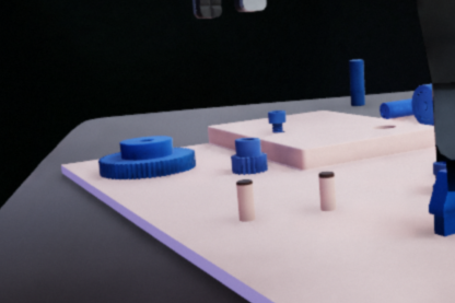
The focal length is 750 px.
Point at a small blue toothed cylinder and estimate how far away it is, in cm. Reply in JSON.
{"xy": [249, 152], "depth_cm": 45.3}
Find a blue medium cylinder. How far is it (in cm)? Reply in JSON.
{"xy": [359, 80], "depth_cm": 79.9}
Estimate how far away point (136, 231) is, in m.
0.368
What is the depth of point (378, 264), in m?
0.276
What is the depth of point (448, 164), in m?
0.189
